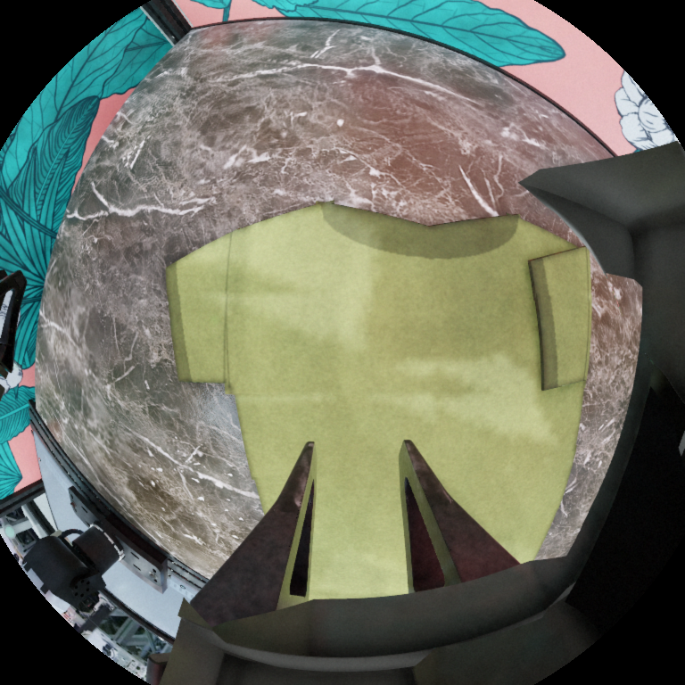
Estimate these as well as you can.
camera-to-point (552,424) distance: 172 mm.
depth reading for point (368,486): 191 mm.
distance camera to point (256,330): 188 mm.
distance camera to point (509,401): 175 mm.
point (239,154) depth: 182 mm.
